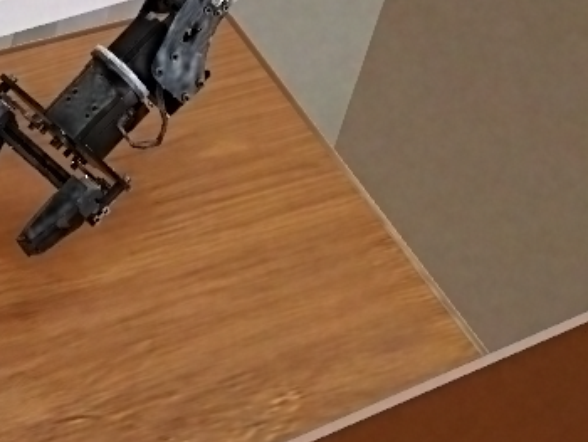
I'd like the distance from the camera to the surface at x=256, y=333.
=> ~2.18 m.
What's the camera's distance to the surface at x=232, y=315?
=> ~2.18 m.
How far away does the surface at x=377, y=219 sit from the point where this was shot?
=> ~2.26 m.
